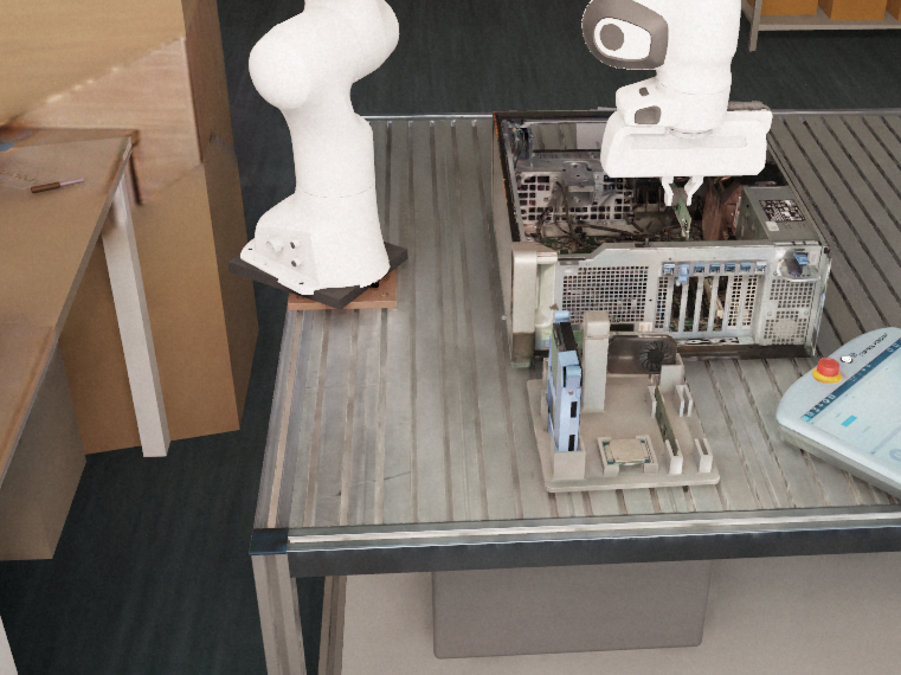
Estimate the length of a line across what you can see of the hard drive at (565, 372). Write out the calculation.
Physical size ≈ 16.6 cm
Opposite edges: (562, 451), (568, 310)
Size in pixels = √((568 - 562)² + (451 - 310)²) = 141 px
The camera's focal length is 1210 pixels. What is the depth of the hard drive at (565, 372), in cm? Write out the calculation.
Depth = focal length × physical size / size in pixels = 1210 × 16.6 / 141 = 142.5 cm
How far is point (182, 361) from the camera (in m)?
2.701
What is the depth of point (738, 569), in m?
2.293
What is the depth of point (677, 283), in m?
1.602
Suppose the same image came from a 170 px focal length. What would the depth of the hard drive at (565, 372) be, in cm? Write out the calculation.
Depth = focal length × physical size / size in pixels = 170 × 16.6 / 141 = 20.0 cm
